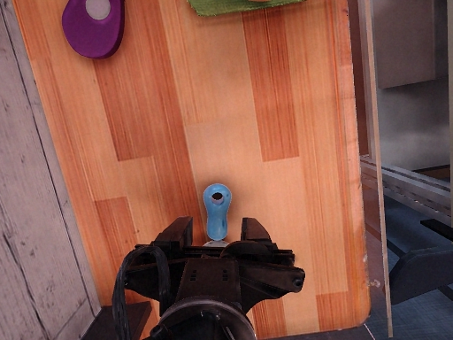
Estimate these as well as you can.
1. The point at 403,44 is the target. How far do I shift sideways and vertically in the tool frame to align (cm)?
You'd move 29.6 cm right and 20.4 cm up.
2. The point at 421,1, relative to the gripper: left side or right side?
The answer is right.
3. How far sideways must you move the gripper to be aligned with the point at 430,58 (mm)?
About 301 mm right, I think.
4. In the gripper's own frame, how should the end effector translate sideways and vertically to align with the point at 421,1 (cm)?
You'd move 28.7 cm right and 25.0 cm up.
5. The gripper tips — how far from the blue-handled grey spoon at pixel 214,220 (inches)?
The gap is 0.3 in.
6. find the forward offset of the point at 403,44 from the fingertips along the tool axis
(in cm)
Roughly 27.0 cm ahead of the tips.
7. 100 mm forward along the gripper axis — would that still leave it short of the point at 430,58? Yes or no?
Yes.
